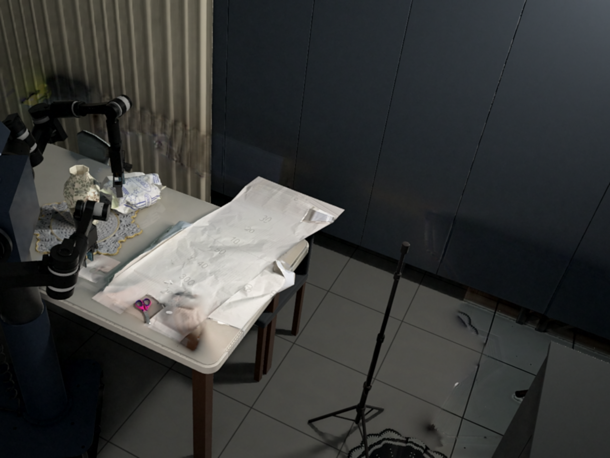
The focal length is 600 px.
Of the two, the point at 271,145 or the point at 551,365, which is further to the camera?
the point at 271,145

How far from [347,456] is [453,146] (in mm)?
1625

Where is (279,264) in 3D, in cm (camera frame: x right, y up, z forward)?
(-10.4, -14.5, 245.5)

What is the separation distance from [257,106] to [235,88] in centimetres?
16.8

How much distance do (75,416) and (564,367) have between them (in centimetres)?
191.5

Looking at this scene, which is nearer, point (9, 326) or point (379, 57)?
point (9, 326)

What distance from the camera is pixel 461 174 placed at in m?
3.194

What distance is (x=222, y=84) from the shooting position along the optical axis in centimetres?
355.5

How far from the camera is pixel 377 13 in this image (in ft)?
9.610

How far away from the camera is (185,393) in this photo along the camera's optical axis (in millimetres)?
2926

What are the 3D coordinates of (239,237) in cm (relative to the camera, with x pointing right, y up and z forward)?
(-28.0, -3.6, 258.7)

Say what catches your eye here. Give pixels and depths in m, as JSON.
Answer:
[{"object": "black tripod stand", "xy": [406, 246], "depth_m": 2.105}, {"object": "long white paper sheet", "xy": [238, 236], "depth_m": 2.591}]

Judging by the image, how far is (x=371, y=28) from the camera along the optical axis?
2.982 meters

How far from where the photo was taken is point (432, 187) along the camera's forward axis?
10.860ft

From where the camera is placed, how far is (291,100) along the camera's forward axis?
3.406 metres

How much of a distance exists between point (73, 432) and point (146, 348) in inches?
28.68

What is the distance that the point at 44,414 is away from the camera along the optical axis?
94.92 inches

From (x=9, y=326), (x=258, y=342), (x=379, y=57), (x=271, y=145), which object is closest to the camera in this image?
(x=9, y=326)
